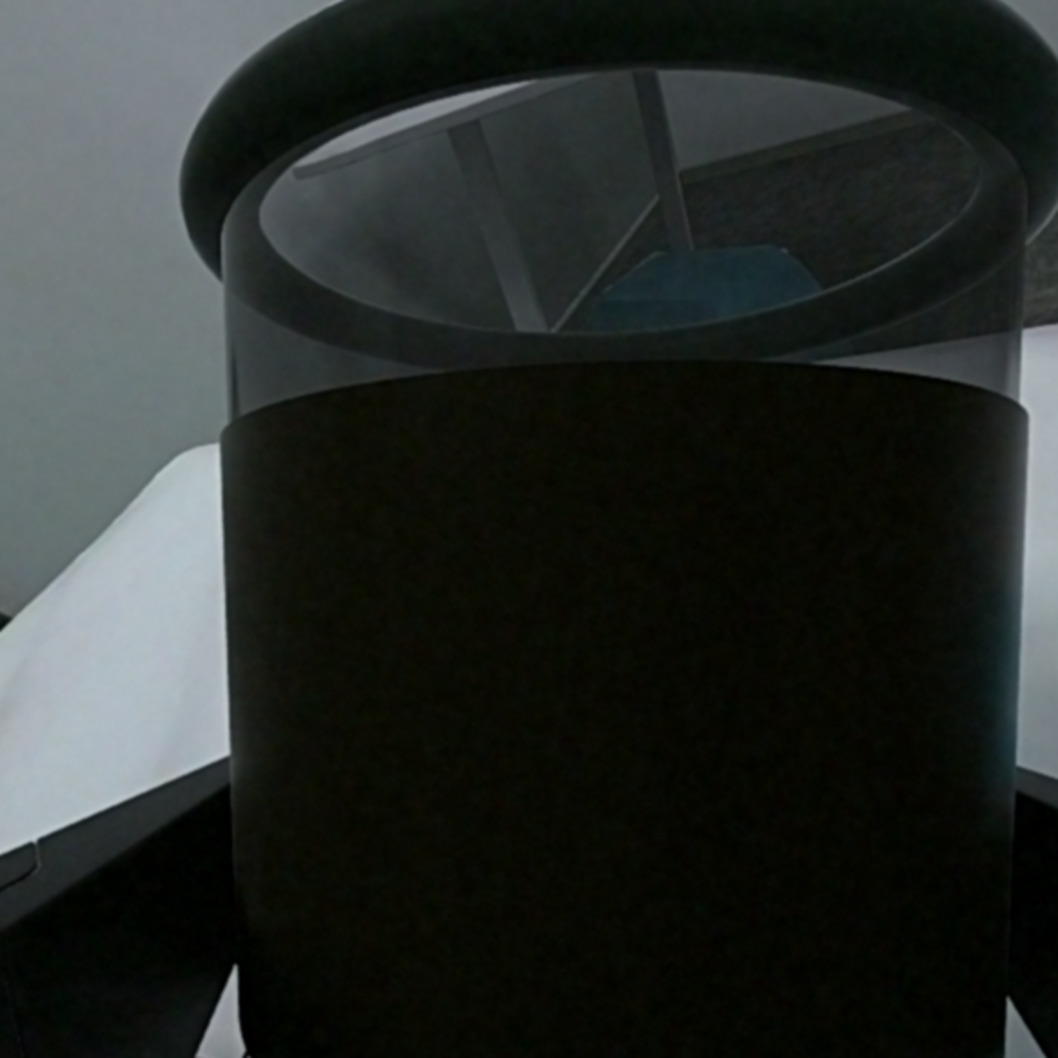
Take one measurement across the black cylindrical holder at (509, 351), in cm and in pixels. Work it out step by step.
Physical span ≈ 6.5 cm
Edge pixels: (227, 648), (1017, 700)
Span in the image = √((1017 − 227)² + (700 − 648)²) = 792 px
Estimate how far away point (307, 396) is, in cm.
6.3
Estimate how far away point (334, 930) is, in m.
0.064
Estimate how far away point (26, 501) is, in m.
1.093
